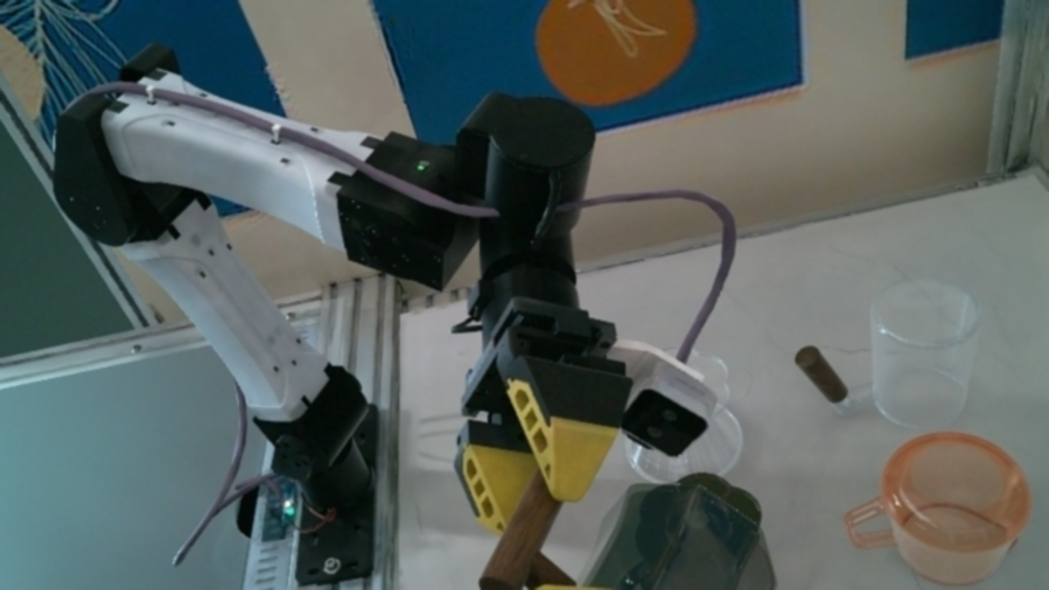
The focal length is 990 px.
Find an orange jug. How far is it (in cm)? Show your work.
Pixel: (948, 541)
Opposite edges: (905, 561), (995, 444)
Span in pixels = sqrt((995 - 905)^2 + (561 - 444)^2) = 148 px
Real span ≈ 11.2 cm
Distance from the camera = focal length * real span / span in pixels = 990 * 11.2 / 148 = 74.9 cm
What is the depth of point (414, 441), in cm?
98.5
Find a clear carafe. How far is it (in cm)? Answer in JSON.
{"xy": [937, 339], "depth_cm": 79.8}
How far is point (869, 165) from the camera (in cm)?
114.1
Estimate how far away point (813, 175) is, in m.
1.144
